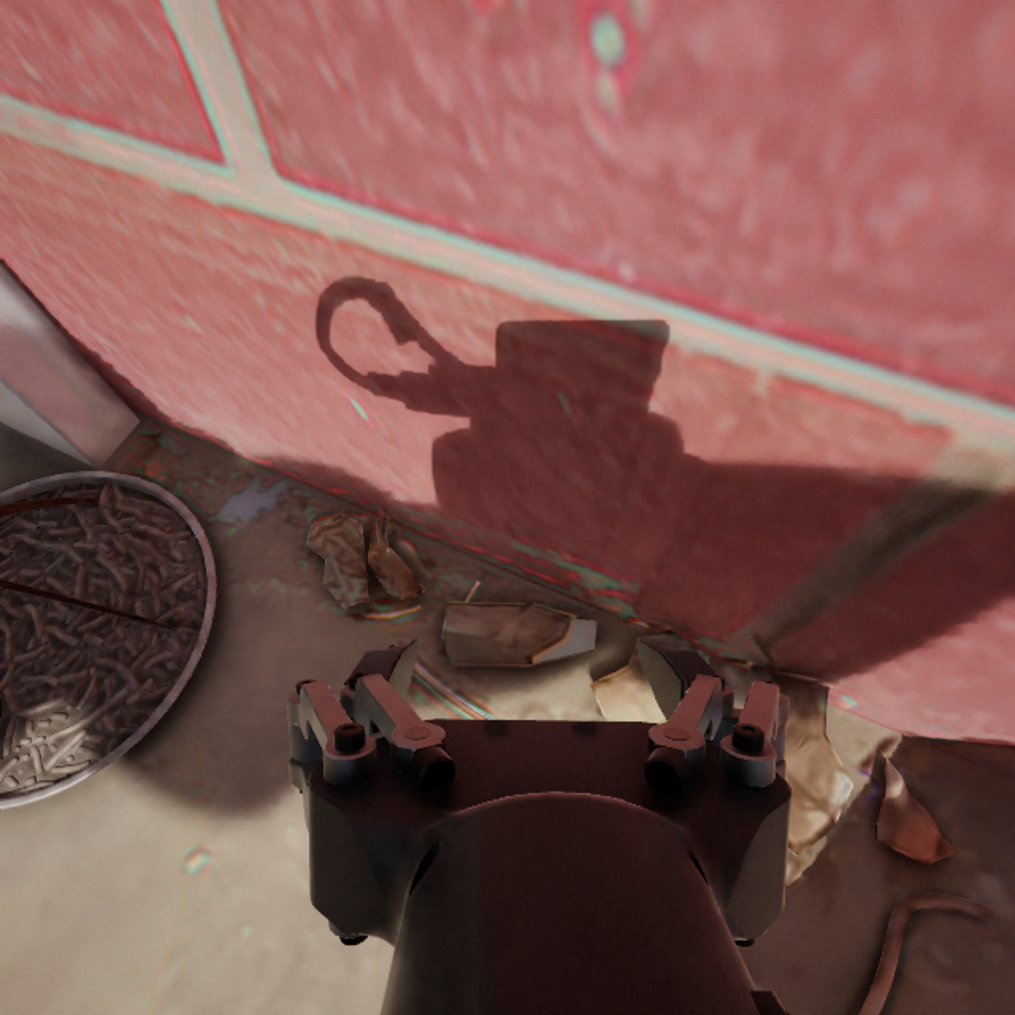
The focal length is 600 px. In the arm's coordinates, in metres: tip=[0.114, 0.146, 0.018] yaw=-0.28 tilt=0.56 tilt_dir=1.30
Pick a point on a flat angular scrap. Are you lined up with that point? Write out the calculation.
Flat angular scrap: at (490, 633)
Where the gripper would land: (523, 672)
Error right in the picture ≈ -0.016 m
Error up in the picture ≈ 0.016 m
Picture right, in the arm's axes = (cos(yaw), sin(yaw)) = (cos(-0.28), sin(-0.28)) = (0.961, -0.276)
Picture up, in the arm's axes = (-sin(yaw), cos(yaw)) = (0.276, 0.961)
Move = error right × picture right + error up × picture up = -0.016 × (0.961, -0.276) + 0.016 × (0.276, 0.961) = (-0.011, 0.020) m
New position = tip + move = (0.114, 0.146) + (-0.011, 0.020) = (0.103, 0.166) m
Distance to move = √((-0.011)² + 0.020²) = 0.023 m
Lined up (within 0.02 m)? 0.023 ≥ 0.02, so no
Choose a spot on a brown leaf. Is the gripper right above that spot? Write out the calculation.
Brown leaf: at (349, 570)
Where the gripper would land: (523, 672)
Error right in the picture ≈ -0.087 m
Error up in the picture ≈ 0.049 m
Picture right, in the arm's axes = (cos(yaw), sin(yaw)) = (cos(-0.28), sin(-0.28)) = (0.961, -0.276)
Picture up, in the arm's axes = (-sin(yaw), cos(yaw)) = (0.276, 0.961)
Move = error right × picture right + error up × picture up = -0.087 × (0.961, -0.276) + 0.049 × (0.276, 0.961) = (-0.070, 0.071) m
New position = tip + move = (0.114, 0.146) + (-0.070, 0.071) = (0.044, 0.217) m
Distance to move = √((-0.070)² + 0.071²) = 0.100 m
Lined up (within 0.02 m)? 0.100 ≥ 0.02, so no
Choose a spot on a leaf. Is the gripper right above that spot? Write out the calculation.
Leaf: at (895, 811)
Where the gripper would land: (523, 672)
Error right in the picture ≈ 0.154 m
Error up in the picture ≈ -0.058 m
Picture right, in the arm's axes = (cos(yaw), sin(yaw)) = (cos(-0.28), sin(-0.28)) = (0.961, -0.276)
Picture up, in the arm's axes = (-sin(yaw), cos(yaw)) = (0.276, 0.961)
Move = error right × picture right + error up × picture up = 0.154 × (0.961, -0.276) + (-0.058) × (0.276, 0.961) = (0.132, -0.098) m
New position = tip + move = (0.114, 0.146) + (0.132, -0.098) = (0.246, 0.048) m
Distance to move = √(0.132² + (-0.098)²) = 0.164 m
Lined up (within 0.02 m)? 0.164 ≥ 0.02, so no
